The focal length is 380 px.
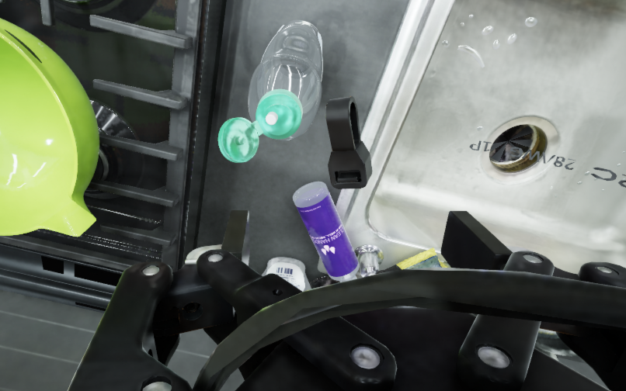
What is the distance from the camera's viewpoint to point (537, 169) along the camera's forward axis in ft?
2.168

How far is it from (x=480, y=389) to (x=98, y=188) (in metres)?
0.434

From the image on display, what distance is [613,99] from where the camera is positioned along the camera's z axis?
599mm

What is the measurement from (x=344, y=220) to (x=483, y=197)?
280 mm

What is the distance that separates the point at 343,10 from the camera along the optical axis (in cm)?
42.0

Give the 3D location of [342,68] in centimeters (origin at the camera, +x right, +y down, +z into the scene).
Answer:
(3.1, -14.4, 44.9)

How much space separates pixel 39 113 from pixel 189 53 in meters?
0.164

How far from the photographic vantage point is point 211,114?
47.0cm

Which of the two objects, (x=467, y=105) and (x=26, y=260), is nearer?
(x=26, y=260)

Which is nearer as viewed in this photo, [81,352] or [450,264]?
[450,264]

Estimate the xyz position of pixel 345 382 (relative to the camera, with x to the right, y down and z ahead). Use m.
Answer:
(0.006, 0.036, 0.073)

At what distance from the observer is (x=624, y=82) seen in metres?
0.586

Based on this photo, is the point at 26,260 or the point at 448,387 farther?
the point at 26,260

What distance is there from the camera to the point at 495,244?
139 mm

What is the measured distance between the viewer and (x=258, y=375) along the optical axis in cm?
7.7

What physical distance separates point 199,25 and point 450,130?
42.3cm

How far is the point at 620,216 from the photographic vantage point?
68.9cm
